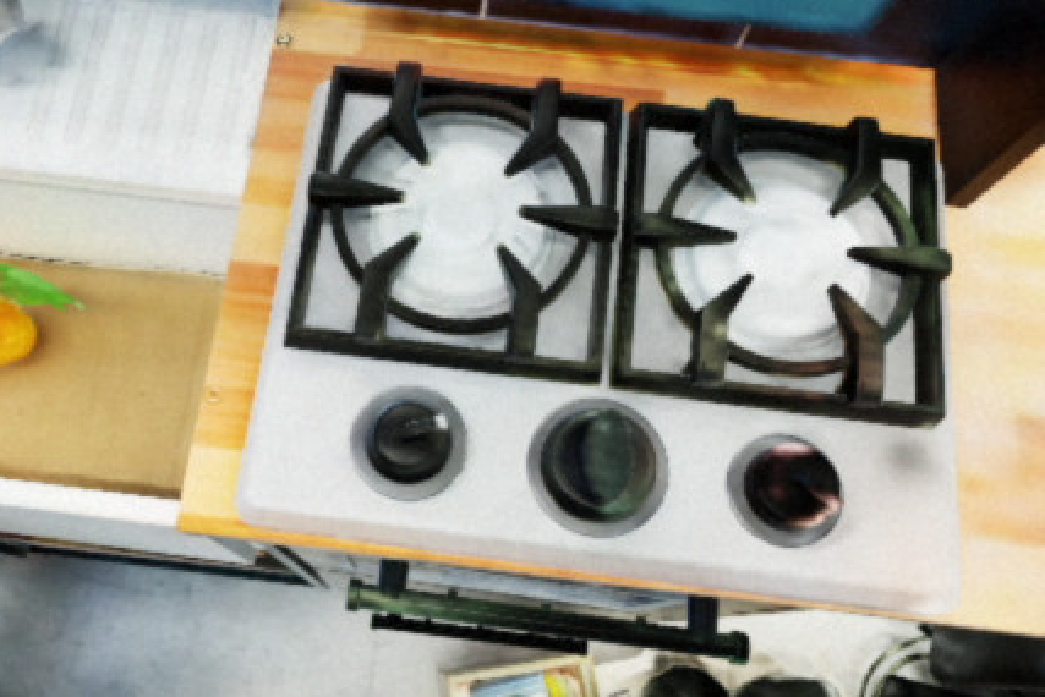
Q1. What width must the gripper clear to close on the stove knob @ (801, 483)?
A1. 37 millimetres.

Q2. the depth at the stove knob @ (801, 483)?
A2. 301 millimetres.

